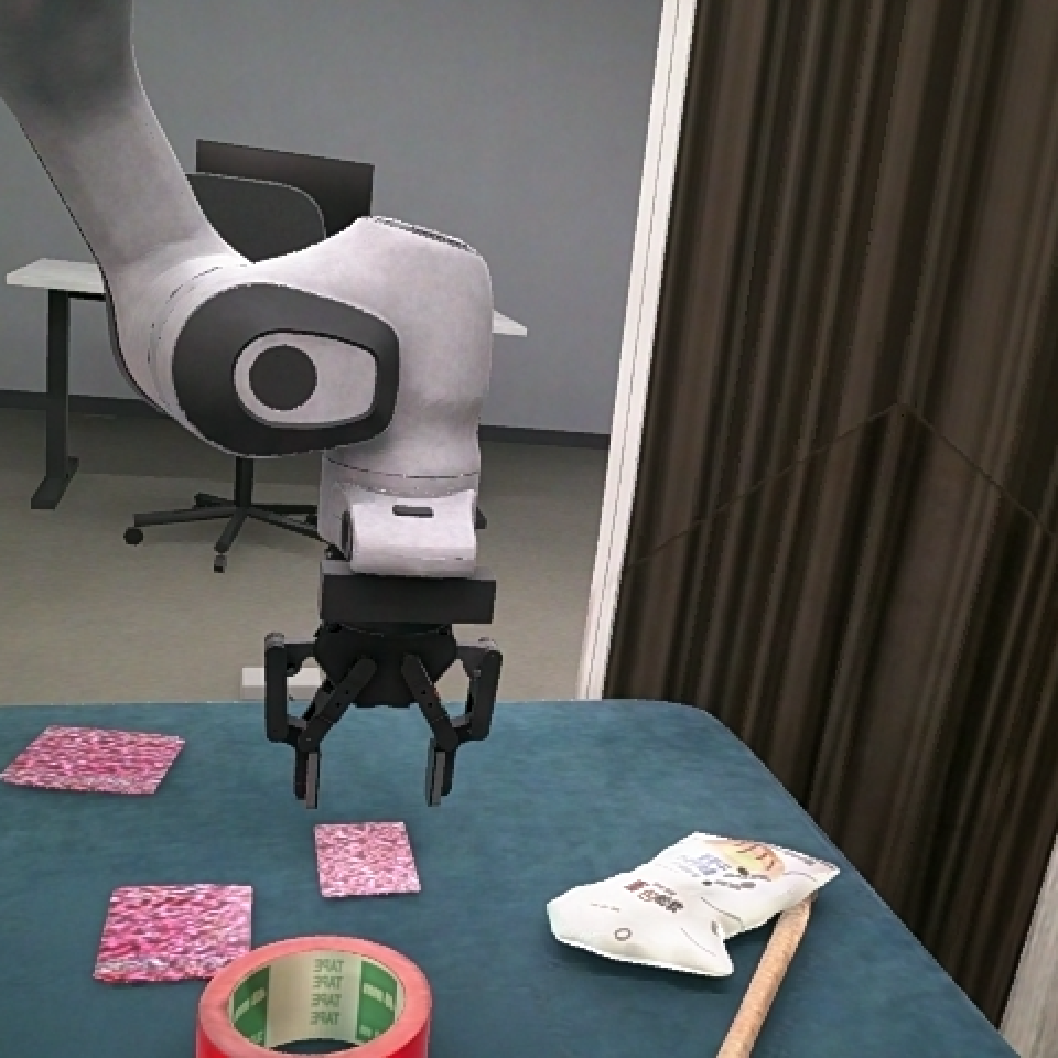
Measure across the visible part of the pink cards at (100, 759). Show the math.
Real size ≈ 9.7 cm
Edge pixels: (20, 754), (169, 765)
Apparent size = √((169 − 20)² + (765 − 754)²) = 149 px
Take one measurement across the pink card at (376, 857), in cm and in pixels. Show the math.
Real size ≈ 5.6 cm
Edge pixels: (317, 861), (411, 855)
Apparent size = √((411 − 317)² + (861 − 855)²) = 94 px
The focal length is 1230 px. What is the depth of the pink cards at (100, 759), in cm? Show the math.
Depth = focal length × real size / apparent size = 1230 × 9.7 / 149 = 80.1 cm
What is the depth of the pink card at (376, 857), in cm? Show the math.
Depth = focal length × real size / apparent size = 1230 × 5.6 / 94 = 73.3 cm
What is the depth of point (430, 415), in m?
0.67
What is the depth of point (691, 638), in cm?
111.9
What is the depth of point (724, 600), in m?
1.11
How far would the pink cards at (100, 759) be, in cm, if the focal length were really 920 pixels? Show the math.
Depth = focal length × real size / apparent size = 920 × 9.7 / 149 = 59.9 cm
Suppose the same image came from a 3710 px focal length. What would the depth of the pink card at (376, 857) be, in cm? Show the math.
Depth = focal length × real size / apparent size = 3710 × 5.6 / 94 = 221.0 cm
